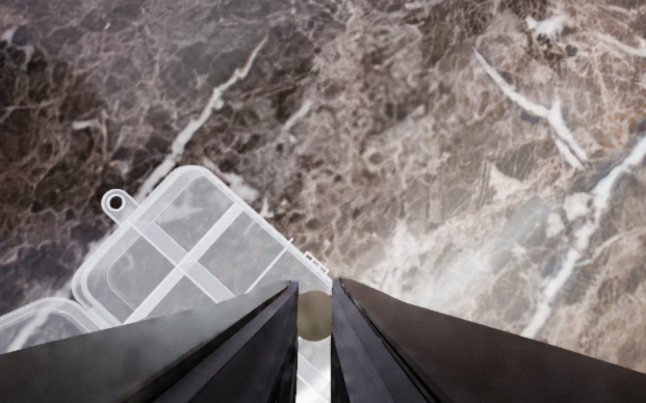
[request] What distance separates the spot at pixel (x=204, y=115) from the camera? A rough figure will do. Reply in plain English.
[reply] From the viewpoint of this photo, the spot at pixel (x=204, y=115) is 14 cm away.
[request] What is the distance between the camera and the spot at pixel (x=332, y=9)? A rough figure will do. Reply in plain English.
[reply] The spot at pixel (x=332, y=9) is at a depth of 15 cm.
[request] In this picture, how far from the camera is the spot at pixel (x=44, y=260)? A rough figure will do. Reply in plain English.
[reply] The spot at pixel (x=44, y=260) has a depth from the camera of 13 cm.
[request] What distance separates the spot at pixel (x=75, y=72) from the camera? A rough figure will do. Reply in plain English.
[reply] The spot at pixel (x=75, y=72) lies at roughly 14 cm from the camera.
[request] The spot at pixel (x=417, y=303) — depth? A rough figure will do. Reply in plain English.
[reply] The distance between the camera and the spot at pixel (x=417, y=303) comes out to 14 cm.
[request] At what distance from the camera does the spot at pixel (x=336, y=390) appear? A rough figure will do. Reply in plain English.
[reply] Along the camera's viewing axis, the spot at pixel (x=336, y=390) is 6 cm out.
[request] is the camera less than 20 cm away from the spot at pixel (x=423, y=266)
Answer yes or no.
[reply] yes
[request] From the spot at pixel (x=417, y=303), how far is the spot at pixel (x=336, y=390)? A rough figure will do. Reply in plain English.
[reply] The direct distance between the spot at pixel (x=417, y=303) and the spot at pixel (x=336, y=390) works out to 9 cm.
